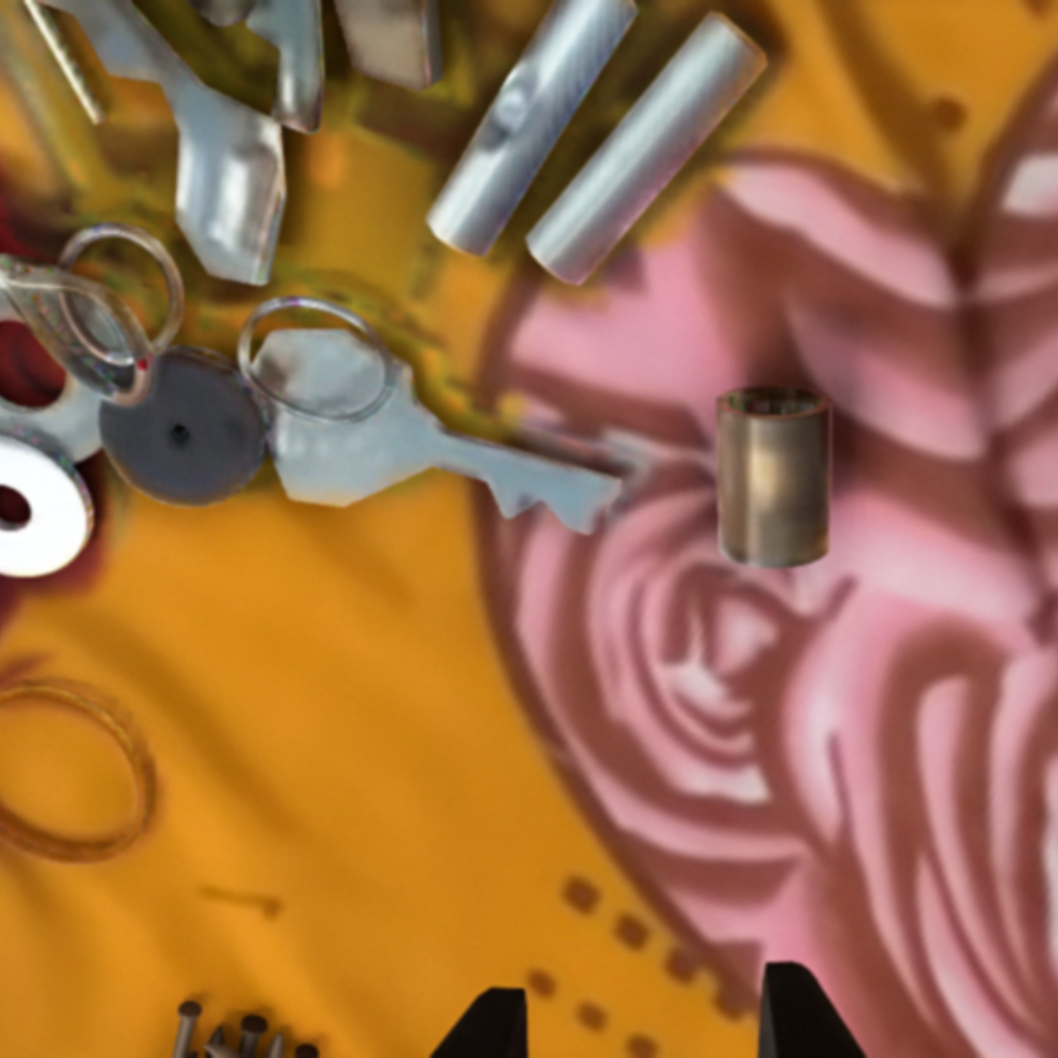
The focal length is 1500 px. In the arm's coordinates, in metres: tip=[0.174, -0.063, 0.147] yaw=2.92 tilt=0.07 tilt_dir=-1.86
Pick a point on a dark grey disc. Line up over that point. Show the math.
Dark grey disc: at (186, 421)
Where the gripper would land: (668, 534)
Error right in the image ≈ -0.062 m
Error up in the image ≈ 0.016 m
Image right, in the arm's axes = (cos(yaw), sin(yaw)) = (cos(2.92), sin(2.92)) = (-0.976, 0.220)
Image up, in the arm's axes = (-sin(yaw), cos(yaw)) = (-0.220, -0.976)
Move = error right * image right + error up * image up = -0.062 * (-0.976, 0.220) + 0.016 * (-0.220, -0.976) = (0.057, -0.029) m
Goal = tip + move = (0.174, -0.063) + (0.057, -0.029) = (0.231, -0.092) m
Length of the move = sqrt(0.057^2 + (-0.029)^2) = 0.064 m
Already lined up (within 0.02 m)? 0.064 >= 0.02, so no
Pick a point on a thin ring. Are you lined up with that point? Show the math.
Thin ring: at (30, 691)
Where the gripper would land: (668, 534)
Error right in the image ≈ -0.088 m
Error up in the image ≈ -0.026 m
Image right, in the arm's axes = (cos(yaw), sin(yaw)) = (cos(2.92), sin(2.92)) = (-0.976, 0.220)
Image up, in the arm's axes = (-sin(yaw), cos(yaw)) = (-0.220, -0.976)
Move = error right * image right + error up * image up = -0.088 * (-0.976, 0.220) + (-0.026) * (-0.220, -0.976) = (0.092, 0.006) m
Goal = tip + move = (0.174, -0.063) + (0.092, 0.006) = (0.266, -0.057) m
Length of the move = sqrt(0.092^2 + 0.006^2) = 0.092 m
Lined up (within 0.02 m)? 0.092 >= 0.02, so no
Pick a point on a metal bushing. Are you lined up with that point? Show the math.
Metal bushing: at (754, 472)
Where the gripper would land: (668, 534)
Error right in the image ≈ 0.010 m
Error up in the image ≈ 0.015 m
Image right, in the arm's axes = (cos(yaw), sin(yaw)) = (cos(2.92), sin(2.92)) = (-0.976, 0.220)
Image up, in the arm's axes = (-sin(yaw), cos(yaw)) = (-0.220, -0.976)
Move = error right * image right + error up * image up = 0.010 * (-0.976, 0.220) + 0.015 * (-0.220, -0.976) = (-0.013, -0.012) m
Goal = tip + move = (0.174, -0.063) + (-0.013, -0.012) = (0.161, -0.075) m
Length of the move = sqrt((-0.013)^2 + (-0.012)^2) = 0.018 m
Lined up (within 0.02 m)? 0.018 < 0.02, so yes
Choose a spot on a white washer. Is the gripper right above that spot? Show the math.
White washer: at (57, 531)
Where the gripper would land: (668, 534)
Error right in the image ≈ -0.081 m
Error up in the image ≈ -0.001 m
Image right, in the arm's axes = (cos(yaw), sin(yaw)) = (cos(2.92), sin(2.92)) = (-0.976, 0.220)
Image up, in the arm's axes = (-sin(yaw), cos(yaw)) = (-0.220, -0.976)
Move = error right * image right + error up * image up = -0.081 * (-0.976, 0.220) + (-0.001) * (-0.220, -0.976) = (0.079, -0.017) m
Goal = tip + move = (0.174, -0.063) + (0.079, -0.017) = (0.253, -0.080) m
Length of the move = sqrt(0.079^2 + (-0.017)^2) = 0.081 m
Lined up (within 0.02 m)? 0.081 >= 0.02, so no
